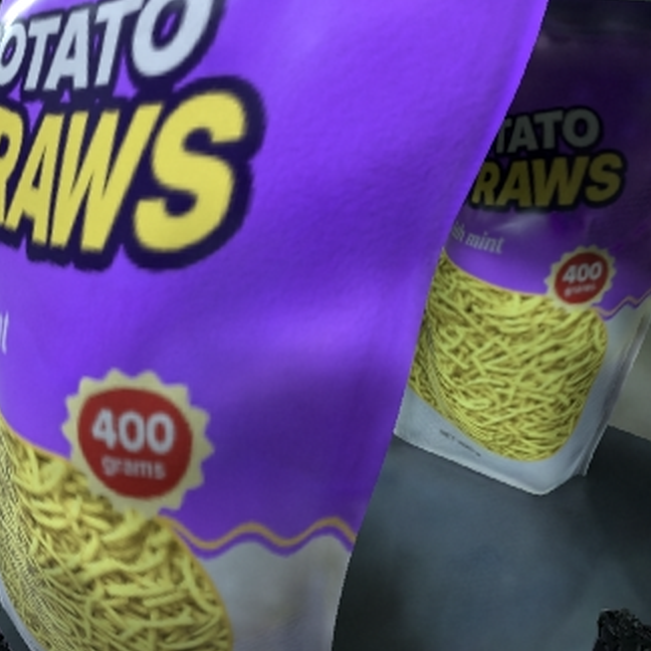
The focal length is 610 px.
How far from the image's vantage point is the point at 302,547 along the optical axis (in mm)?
122

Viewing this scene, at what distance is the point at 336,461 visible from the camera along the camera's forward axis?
0.116 m

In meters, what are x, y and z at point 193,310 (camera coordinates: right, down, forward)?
(-0.022, -0.002, 0.099)

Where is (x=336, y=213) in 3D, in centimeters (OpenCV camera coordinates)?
(0.2, -1.8, 9.6)

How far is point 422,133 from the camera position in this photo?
0.092 m

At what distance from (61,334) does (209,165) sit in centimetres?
4.4

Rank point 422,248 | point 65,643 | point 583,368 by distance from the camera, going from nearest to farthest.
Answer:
point 422,248, point 65,643, point 583,368

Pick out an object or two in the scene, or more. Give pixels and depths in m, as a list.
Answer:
- purple packet (153, 264): 0.094 m

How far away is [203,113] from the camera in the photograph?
0.285 ft

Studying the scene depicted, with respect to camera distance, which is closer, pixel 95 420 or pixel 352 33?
pixel 352 33

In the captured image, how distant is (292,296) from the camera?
0.338 ft

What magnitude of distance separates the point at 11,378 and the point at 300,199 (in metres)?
0.074

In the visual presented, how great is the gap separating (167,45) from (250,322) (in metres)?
0.049

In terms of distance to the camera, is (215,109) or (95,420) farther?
(95,420)

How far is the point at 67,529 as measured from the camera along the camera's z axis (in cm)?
12.6

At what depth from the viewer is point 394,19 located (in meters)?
0.084

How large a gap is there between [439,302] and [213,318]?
0.240 meters

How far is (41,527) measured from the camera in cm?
12.9
